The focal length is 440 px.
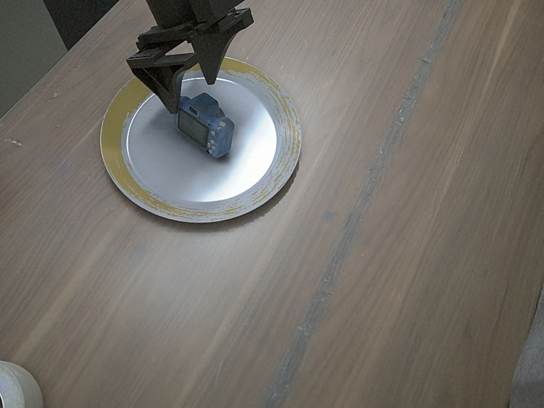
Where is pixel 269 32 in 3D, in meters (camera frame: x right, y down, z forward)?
(-0.004, -0.267, 0.689)

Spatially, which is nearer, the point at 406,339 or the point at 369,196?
the point at 406,339

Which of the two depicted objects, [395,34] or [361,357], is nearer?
[361,357]

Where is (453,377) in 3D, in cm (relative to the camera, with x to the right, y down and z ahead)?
(20.6, 19.6, 49.4)

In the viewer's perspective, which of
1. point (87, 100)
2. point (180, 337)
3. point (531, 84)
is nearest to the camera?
point (180, 337)

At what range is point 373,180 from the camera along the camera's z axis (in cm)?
59.2

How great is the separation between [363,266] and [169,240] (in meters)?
0.238

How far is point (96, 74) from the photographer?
2.078 feet

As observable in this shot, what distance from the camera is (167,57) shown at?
1.616 feet

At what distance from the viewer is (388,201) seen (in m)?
0.581

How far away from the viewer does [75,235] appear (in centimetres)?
53.5

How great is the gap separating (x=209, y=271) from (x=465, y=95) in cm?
46.5

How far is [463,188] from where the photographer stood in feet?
1.957

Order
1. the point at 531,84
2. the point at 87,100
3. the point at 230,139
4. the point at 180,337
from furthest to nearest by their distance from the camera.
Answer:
the point at 531,84
the point at 87,100
the point at 230,139
the point at 180,337

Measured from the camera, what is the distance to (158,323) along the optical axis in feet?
1.637

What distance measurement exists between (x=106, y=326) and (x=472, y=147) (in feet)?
1.754

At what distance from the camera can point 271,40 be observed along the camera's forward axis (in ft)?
2.240

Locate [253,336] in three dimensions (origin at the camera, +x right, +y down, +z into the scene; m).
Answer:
(-0.021, 0.150, 0.499)

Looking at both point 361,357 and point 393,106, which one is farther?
point 393,106

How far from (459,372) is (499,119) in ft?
1.233

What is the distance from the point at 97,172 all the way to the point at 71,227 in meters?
0.078

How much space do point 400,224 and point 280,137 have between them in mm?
199

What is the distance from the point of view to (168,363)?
1.582 feet
